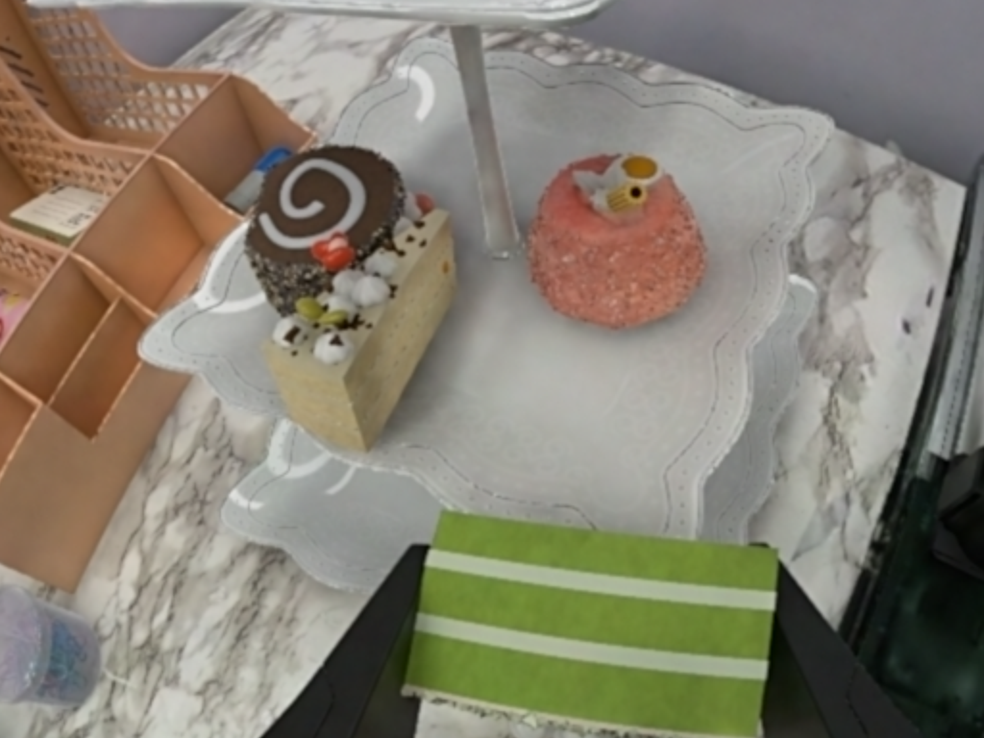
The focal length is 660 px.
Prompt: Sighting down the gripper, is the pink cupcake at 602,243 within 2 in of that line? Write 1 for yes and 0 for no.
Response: 1

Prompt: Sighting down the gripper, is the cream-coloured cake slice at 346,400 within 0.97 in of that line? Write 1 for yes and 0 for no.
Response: 0

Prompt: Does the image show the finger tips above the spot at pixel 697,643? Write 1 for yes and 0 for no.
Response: 1.

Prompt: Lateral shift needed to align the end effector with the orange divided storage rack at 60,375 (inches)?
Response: Best guess: 12.2 in to the left.

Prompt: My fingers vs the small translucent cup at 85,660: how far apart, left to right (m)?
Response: 0.260 m to the left.

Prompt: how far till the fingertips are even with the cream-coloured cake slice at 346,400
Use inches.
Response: Roughly 1.6 in ahead of the tips.

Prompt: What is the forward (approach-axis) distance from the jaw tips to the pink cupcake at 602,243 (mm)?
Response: Close to 91 mm.

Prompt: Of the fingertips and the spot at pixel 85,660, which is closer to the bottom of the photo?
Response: The spot at pixel 85,660 is closer to the bottom edge than the fingertips.

